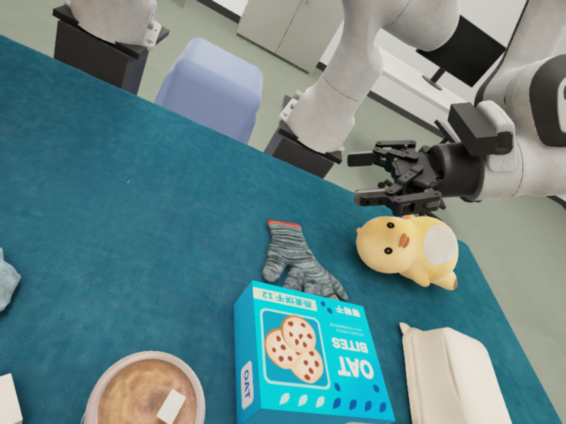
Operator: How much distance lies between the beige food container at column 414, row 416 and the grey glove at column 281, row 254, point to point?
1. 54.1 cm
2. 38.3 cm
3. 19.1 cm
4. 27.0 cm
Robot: 4
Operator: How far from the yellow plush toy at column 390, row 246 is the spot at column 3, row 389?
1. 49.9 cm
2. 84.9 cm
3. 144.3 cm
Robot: 1
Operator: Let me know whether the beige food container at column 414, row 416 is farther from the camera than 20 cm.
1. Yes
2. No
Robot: 1
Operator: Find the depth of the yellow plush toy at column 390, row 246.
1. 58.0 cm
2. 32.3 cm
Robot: 1
